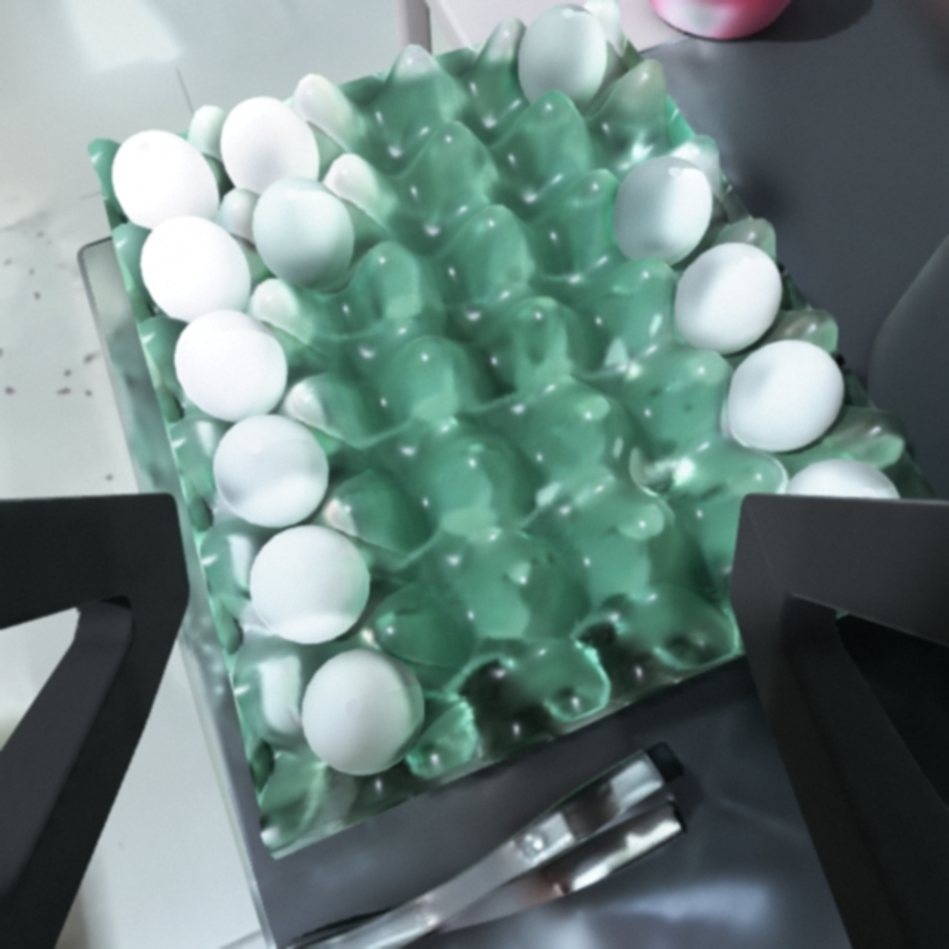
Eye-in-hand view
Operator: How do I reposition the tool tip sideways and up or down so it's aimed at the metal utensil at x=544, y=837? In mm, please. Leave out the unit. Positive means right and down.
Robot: [31, 215]
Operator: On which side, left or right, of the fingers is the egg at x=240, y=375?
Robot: left
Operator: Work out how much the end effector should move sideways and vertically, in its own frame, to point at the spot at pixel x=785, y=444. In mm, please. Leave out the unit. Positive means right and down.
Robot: [125, 56]
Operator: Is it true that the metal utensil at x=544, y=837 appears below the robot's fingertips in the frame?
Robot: yes
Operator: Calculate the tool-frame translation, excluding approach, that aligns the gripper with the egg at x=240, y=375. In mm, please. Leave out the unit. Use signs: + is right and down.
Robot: [-88, 28]
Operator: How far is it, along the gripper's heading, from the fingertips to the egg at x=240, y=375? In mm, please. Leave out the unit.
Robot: 201
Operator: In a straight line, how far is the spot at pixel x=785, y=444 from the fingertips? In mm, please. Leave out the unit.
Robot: 243
